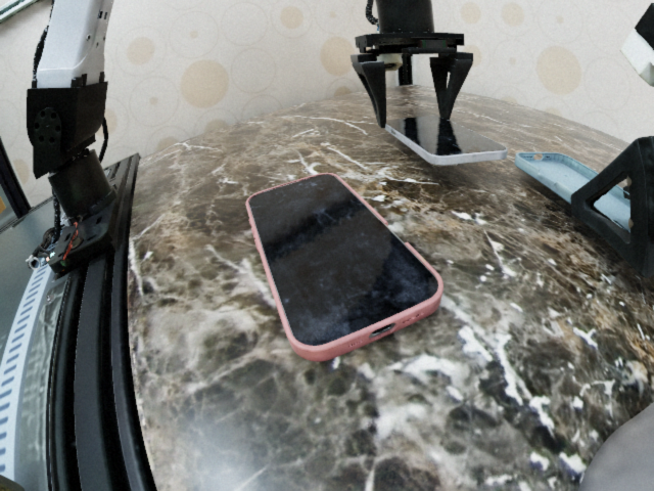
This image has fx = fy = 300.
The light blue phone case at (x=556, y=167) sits 209 mm from the camera.
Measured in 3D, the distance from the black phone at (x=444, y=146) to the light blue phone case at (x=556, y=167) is 122 mm.
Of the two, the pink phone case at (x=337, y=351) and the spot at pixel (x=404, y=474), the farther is the pink phone case at (x=337, y=351).
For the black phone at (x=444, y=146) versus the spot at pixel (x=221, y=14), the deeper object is the spot at pixel (x=221, y=14).
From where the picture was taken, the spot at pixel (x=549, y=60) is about 402 mm away.
